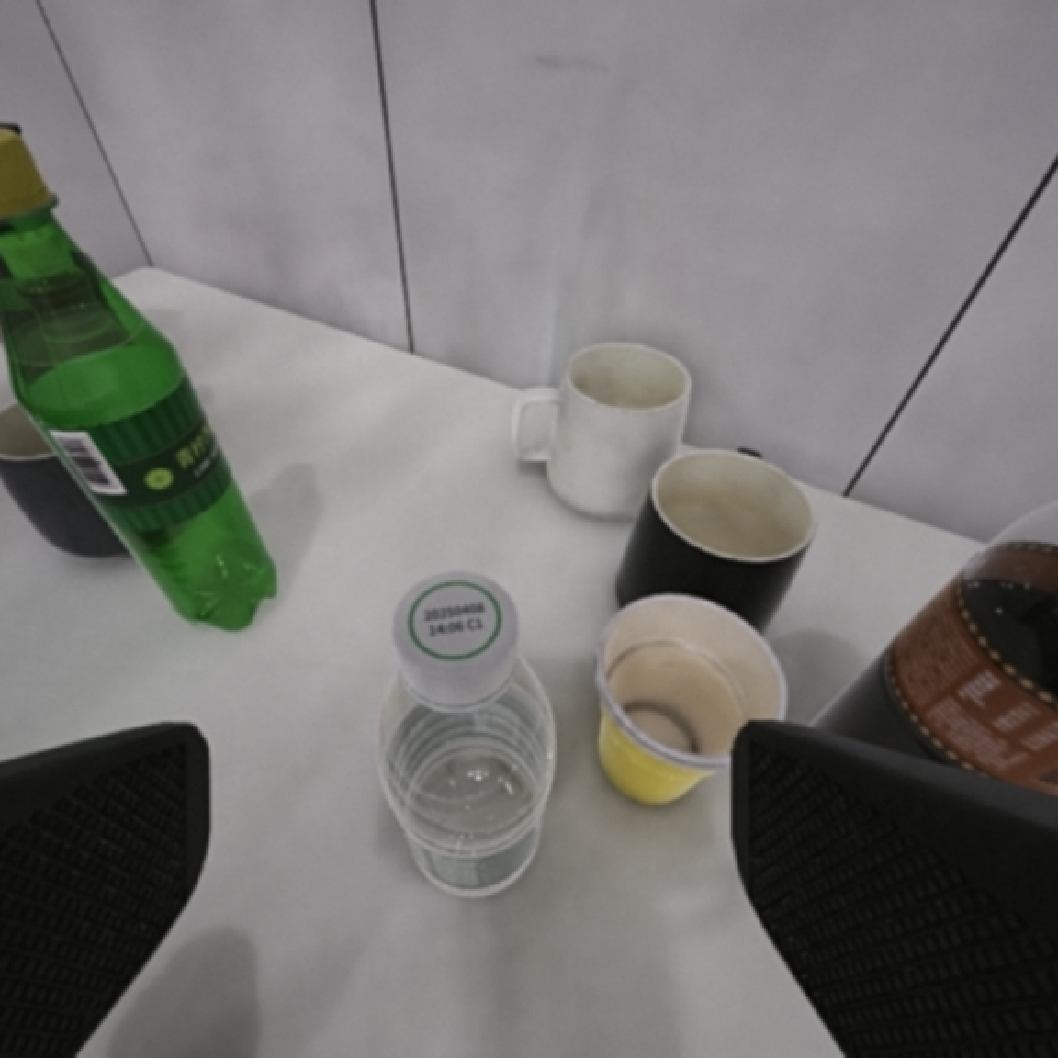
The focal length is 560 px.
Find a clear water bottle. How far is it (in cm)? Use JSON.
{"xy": [480, 754], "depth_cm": 14.7}
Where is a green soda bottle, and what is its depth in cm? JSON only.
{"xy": [74, 384], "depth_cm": 20.6}
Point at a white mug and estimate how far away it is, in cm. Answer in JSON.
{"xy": [601, 417], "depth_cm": 34.4}
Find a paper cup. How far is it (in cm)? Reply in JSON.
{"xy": [686, 658], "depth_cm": 26.5}
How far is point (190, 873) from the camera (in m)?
0.07
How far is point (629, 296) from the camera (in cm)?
40.7
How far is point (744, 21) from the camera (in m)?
0.28
